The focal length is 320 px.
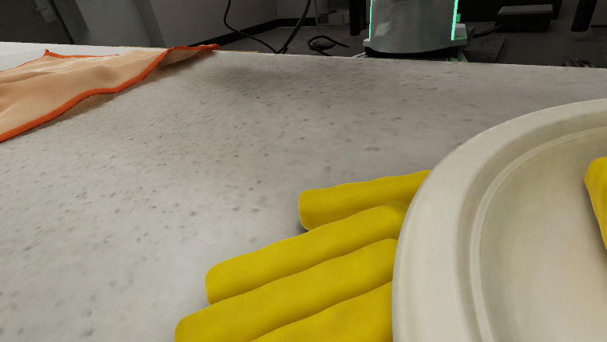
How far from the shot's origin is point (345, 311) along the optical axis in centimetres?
5.9

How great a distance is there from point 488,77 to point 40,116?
278 mm

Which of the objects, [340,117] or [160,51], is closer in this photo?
[340,117]

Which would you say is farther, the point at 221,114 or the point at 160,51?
the point at 160,51

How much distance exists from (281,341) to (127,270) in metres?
0.057

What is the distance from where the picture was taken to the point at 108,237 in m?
0.103

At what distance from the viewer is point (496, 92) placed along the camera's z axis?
16.2 cm

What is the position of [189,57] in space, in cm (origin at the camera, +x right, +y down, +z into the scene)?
(-12.2, -12.1, 33.9)

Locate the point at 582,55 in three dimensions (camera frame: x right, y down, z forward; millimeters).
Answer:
(541, -224, 614)

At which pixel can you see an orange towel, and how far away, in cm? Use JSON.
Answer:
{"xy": [32, 92], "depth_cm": 23.6}

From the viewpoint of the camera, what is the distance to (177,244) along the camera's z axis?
0.096m

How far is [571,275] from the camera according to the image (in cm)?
6.9

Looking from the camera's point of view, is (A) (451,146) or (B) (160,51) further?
(B) (160,51)

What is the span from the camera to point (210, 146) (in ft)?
0.491

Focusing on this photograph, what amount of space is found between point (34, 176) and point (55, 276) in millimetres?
81

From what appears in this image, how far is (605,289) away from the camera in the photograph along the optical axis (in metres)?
0.065

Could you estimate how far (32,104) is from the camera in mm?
222

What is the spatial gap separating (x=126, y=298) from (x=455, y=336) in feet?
0.252
